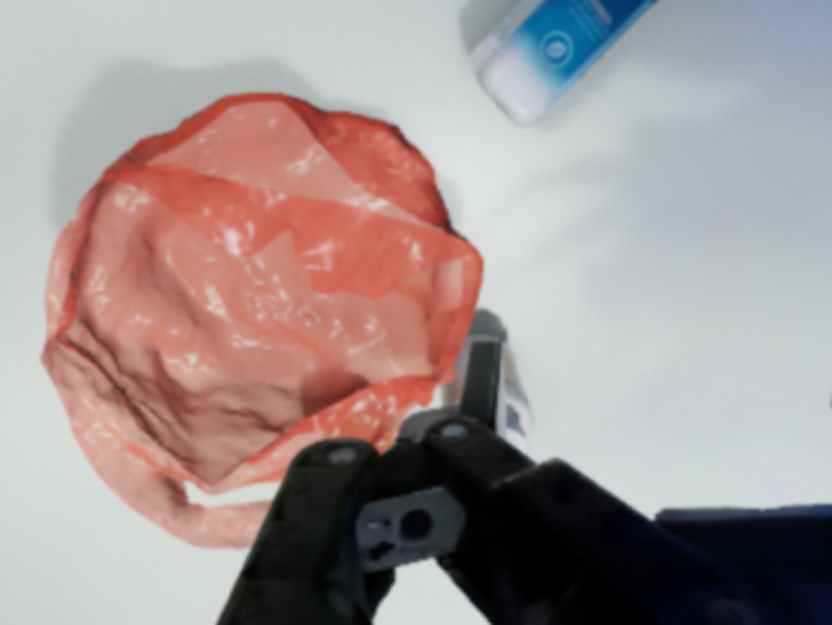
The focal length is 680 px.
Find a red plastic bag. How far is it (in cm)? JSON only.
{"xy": [254, 298], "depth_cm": 42.2}
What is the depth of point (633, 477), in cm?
55.4
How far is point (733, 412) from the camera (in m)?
0.535
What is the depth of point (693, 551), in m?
0.080
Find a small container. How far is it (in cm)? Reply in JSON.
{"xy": [514, 61], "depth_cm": 32.2}
